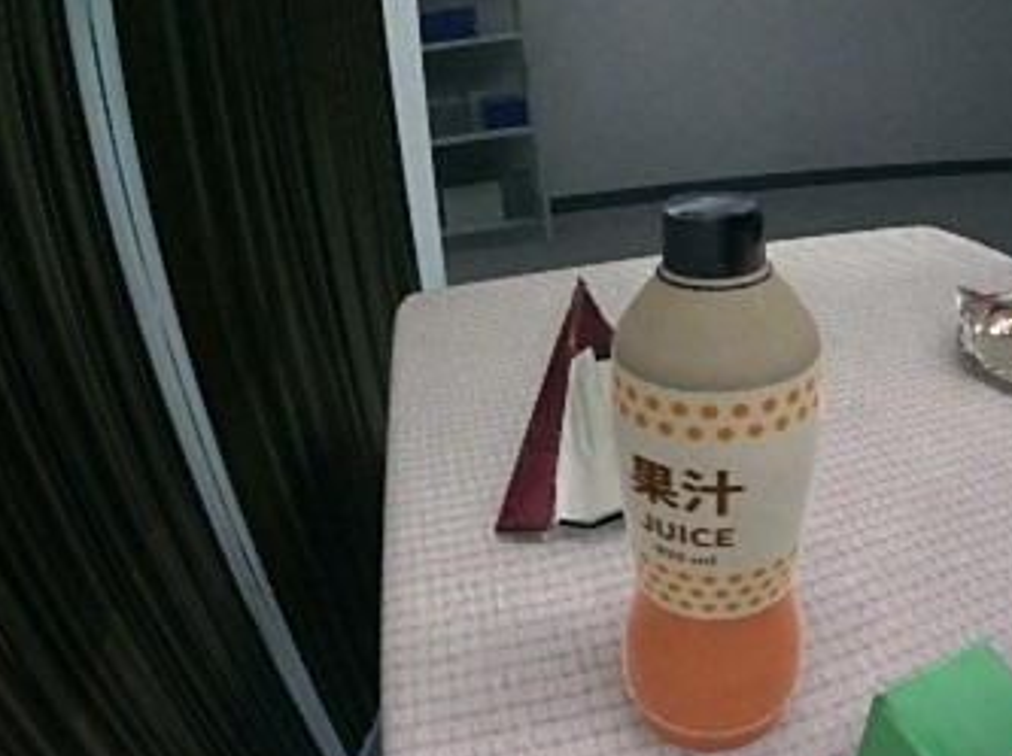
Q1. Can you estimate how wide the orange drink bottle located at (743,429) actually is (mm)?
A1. 55 mm

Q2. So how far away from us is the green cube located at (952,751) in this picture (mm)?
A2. 186 mm

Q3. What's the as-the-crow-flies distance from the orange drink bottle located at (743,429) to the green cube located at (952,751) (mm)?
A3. 120 mm

